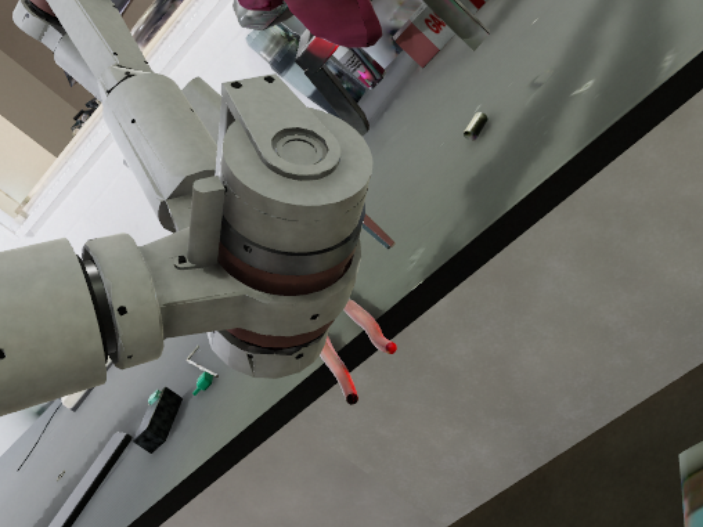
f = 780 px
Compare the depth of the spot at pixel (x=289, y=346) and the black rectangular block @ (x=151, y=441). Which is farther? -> the black rectangular block @ (x=151, y=441)
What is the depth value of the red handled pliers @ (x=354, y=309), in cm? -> roughly 66.9 cm
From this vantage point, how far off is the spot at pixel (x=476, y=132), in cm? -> roughly 74.0 cm
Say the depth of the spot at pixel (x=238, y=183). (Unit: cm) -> roughly 32.2 cm
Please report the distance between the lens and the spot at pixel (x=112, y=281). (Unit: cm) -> roughly 32.8 cm
